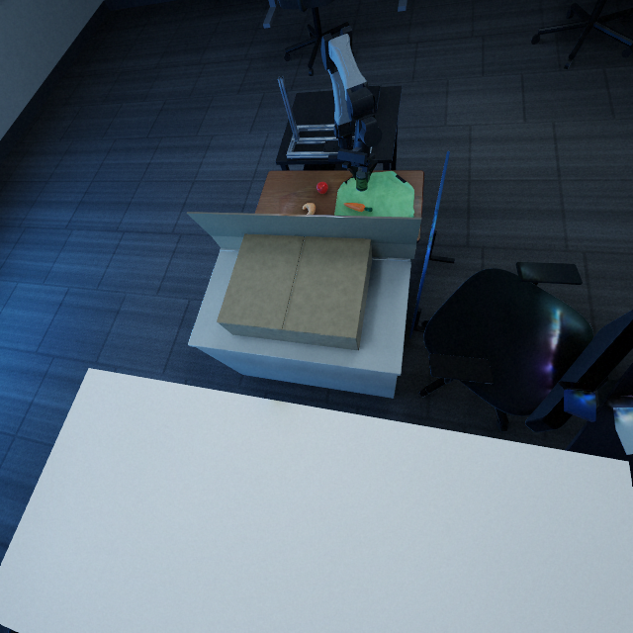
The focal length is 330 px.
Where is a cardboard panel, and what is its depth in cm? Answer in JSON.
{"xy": [399, 234], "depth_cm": 111.3}
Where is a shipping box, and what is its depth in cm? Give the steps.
Pixel: (266, 305)
Edge pixels: (230, 278), (366, 295)
Size in the image = √((366 - 230)² + (295 - 278)²) = 137 px
True size ≈ 51.0 cm
Distance = focal length × true size / size in the image = 330 × 51.0 / 137 = 122.8 cm
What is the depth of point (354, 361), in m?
1.15
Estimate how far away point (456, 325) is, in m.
1.27
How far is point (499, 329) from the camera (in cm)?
123.5
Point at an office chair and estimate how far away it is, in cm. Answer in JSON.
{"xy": [523, 357], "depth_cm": 118.1}
